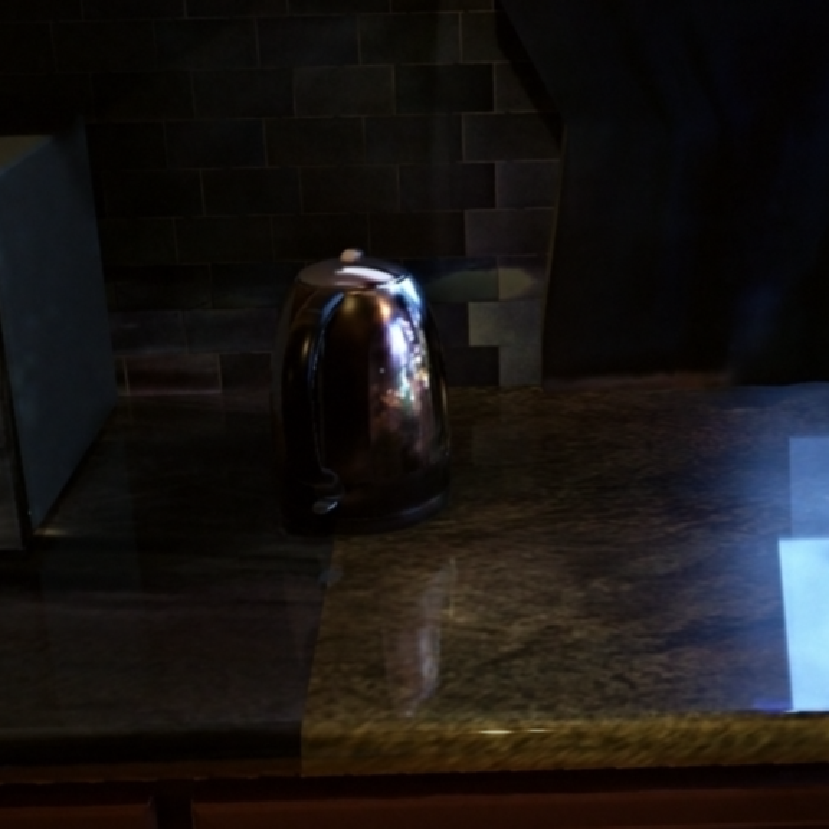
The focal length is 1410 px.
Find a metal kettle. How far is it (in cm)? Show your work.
Pixel: (333, 399)
Edges: (354, 247), (364, 535)
Size in pixels = sqrt((364 - 354)^2 + (535 - 247)^2) = 288 px
Real size: about 23.4 cm
Distance = focal length * real size / size in pixels = 1410 * 23.4 / 288 = 114.6 cm
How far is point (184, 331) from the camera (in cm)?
146.3
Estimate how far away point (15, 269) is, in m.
1.108
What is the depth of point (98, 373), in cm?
135.0
